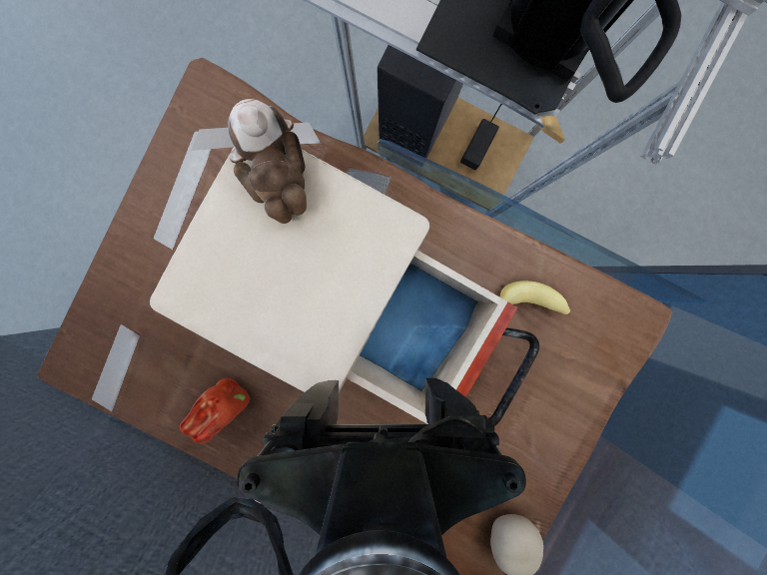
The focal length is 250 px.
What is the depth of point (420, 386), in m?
0.239
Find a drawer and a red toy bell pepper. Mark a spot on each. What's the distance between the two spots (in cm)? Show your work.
Drawer: at (481, 344), depth ≈ 19.5 cm
Red toy bell pepper: at (219, 405), depth ≈ 24.4 cm
Gap across the image ≈ 24.7 cm
Depth gap = 24.4 − 19.5 = 4.9 cm
Total distance = √(gap across the image² + depth gap²) = √(24.7² + 4.9²) = 25.2 cm
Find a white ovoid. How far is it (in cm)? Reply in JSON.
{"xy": [521, 550], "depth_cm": 25.0}
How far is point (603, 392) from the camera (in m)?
0.283
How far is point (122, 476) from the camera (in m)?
0.238
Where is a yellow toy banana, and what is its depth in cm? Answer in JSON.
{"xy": [546, 296], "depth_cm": 25.8}
